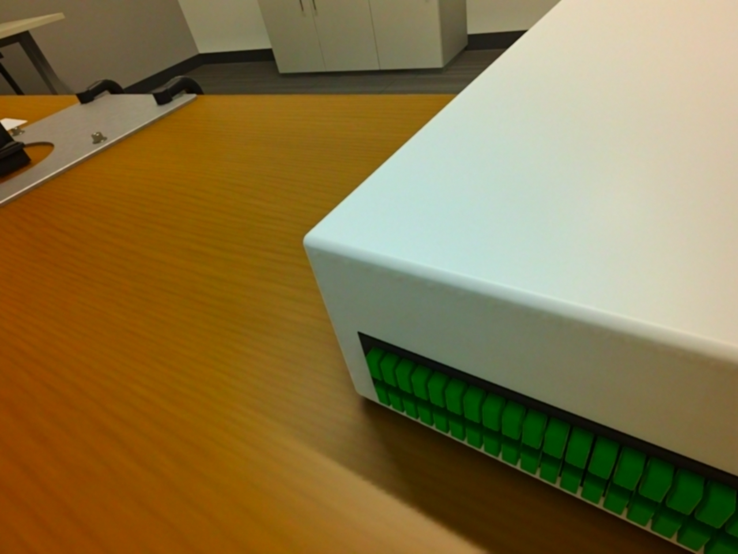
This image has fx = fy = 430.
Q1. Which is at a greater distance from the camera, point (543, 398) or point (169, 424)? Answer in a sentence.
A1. Of the two, point (543, 398) and point (169, 424), the farther is point (169, 424).

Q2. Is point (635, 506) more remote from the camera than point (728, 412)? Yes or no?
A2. yes

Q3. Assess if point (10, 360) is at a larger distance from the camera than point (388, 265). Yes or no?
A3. yes

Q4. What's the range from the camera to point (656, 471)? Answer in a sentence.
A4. The camera is separated from point (656, 471) by 8.8 centimetres.

